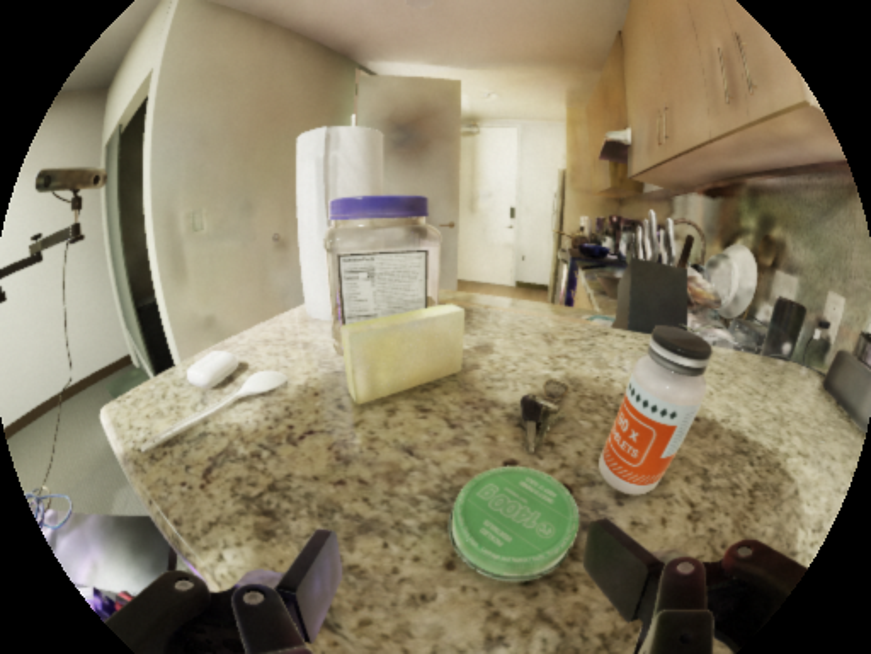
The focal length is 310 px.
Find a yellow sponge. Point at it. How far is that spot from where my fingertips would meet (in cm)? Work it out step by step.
Where the fingertips would meet: pixel (464, 540), depth ≈ 9.5 cm
Yellow sponge: pixel (422, 346), depth ≈ 27.4 cm
Ahead = object depth - fingertip depth = 27.4 - 9.5 = 17.9 cm
Right of the fingertips ≈ -2.2 cm
Down from the fingertips ≈ -6.3 cm
Straight-line distance = sqrt(ahead^2 + right^2 + down^2) = sqrt(17.9^2 + (-2.2)^2 + (-6.3)^2) = 19.1 cm
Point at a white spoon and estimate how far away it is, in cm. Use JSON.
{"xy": [276, 378], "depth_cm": 27.0}
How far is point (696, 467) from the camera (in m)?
0.16
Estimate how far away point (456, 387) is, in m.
0.28
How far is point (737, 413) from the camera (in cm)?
20.7
